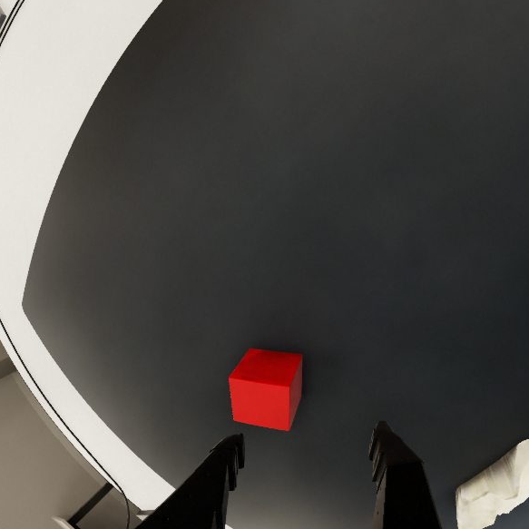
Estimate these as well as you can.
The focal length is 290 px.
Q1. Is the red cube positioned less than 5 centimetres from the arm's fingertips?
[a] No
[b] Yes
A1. b

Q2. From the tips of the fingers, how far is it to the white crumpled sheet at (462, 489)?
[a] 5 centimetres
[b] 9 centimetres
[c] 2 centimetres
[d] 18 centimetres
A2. d

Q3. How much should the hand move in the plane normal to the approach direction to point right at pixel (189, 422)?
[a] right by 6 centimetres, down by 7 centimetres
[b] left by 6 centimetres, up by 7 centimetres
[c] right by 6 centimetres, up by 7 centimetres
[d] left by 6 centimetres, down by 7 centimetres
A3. d

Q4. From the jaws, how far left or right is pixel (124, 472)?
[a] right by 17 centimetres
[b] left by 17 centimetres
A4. b

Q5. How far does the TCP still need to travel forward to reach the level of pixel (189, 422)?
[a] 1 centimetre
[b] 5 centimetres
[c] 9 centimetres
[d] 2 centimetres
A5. c

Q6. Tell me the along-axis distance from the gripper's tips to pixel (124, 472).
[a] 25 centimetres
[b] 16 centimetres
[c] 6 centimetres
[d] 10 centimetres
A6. b

